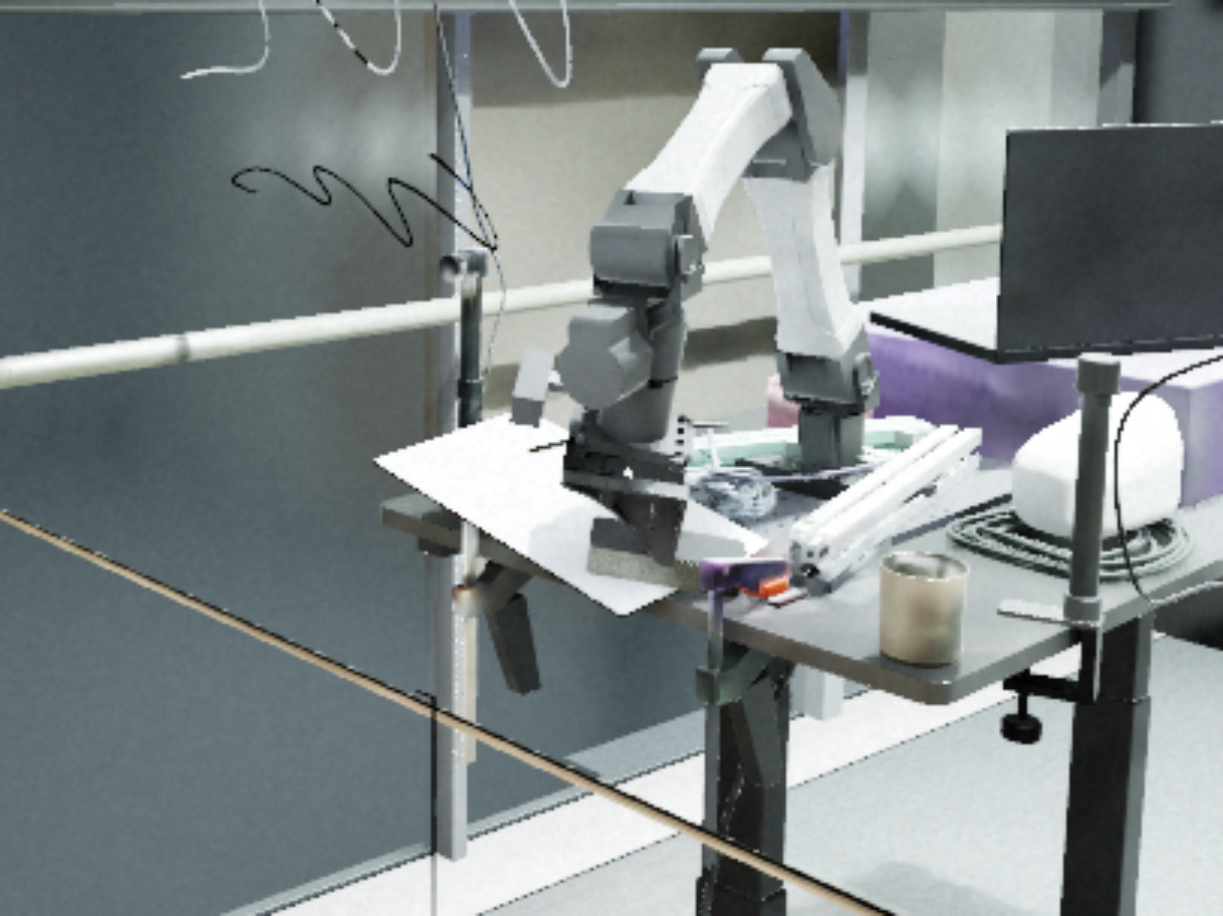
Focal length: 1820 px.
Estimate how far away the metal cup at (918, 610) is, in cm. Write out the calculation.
Physical span ≈ 5.9 cm
Endpoints: (879, 610), (963, 610)
Span in the image = 963 - 879 = 84 px
Distance from the camera = focal length * physical span / span in the image = 1820 * 5.9 / 84 = 127.8 cm
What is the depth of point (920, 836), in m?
3.010
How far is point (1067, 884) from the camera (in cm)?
222.7
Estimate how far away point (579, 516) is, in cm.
160.2
